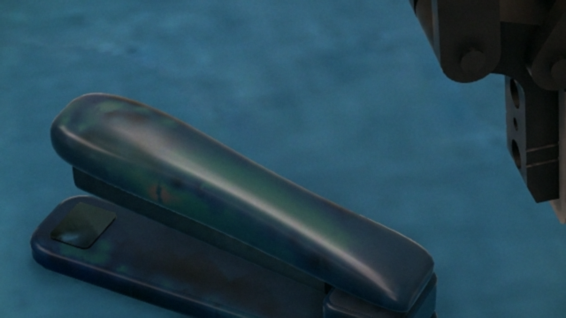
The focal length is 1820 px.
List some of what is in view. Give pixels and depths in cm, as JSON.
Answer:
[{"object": "black stapler", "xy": [215, 237], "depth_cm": 51.0}]

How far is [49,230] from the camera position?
21.30 inches

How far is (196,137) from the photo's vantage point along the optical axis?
50.8 cm

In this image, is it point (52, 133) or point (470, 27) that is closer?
point (470, 27)

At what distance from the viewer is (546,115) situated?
1.204 feet

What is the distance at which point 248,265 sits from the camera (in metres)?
0.53

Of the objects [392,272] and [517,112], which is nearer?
[517,112]

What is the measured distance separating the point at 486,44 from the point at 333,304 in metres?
0.16

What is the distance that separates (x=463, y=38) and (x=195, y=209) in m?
0.17

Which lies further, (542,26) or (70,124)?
(70,124)

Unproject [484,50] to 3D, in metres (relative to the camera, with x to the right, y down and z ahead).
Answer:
(0.039, -0.021, 0.347)

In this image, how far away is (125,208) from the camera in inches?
21.57

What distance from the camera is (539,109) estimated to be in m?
0.37

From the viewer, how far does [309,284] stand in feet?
1.65

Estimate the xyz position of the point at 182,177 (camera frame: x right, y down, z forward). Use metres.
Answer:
(-0.028, 0.005, 0.497)

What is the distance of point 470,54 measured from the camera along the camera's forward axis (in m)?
0.34

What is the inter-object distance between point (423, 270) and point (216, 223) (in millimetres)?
58
